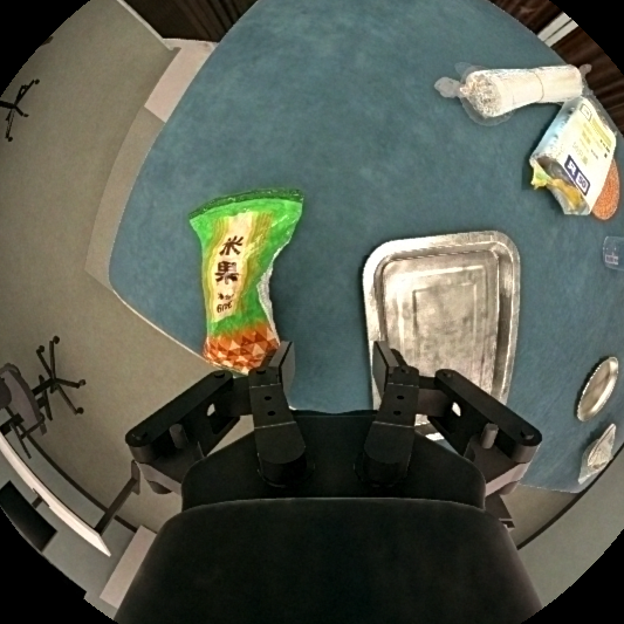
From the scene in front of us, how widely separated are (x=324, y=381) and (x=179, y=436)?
232 millimetres

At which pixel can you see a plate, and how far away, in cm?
(590, 404), 28.0 cm

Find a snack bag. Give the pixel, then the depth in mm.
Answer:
(233,261), 190 mm

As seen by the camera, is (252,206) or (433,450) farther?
(252,206)

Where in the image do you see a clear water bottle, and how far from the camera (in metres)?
(611, 259), 0.193 metres

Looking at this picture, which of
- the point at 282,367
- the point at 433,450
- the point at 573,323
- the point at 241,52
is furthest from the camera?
the point at 573,323

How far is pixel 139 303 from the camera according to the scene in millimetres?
288

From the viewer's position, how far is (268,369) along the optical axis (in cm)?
11.6

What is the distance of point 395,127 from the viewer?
21.2 cm

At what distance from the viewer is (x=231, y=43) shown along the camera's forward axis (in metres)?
0.188

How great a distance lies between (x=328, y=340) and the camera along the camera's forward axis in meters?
0.279

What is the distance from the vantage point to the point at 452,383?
0.094m

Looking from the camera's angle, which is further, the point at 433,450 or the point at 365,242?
the point at 365,242

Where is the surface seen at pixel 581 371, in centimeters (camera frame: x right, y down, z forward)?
(45.5, 10.9, 26.5)

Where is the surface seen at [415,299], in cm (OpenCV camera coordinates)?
(10.7, -1.3, 25.6)

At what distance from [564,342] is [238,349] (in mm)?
441

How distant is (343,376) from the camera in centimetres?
29.0

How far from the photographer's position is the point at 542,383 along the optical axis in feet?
0.904

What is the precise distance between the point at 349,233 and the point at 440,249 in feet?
0.305

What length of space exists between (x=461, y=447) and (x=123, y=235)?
1.255ft
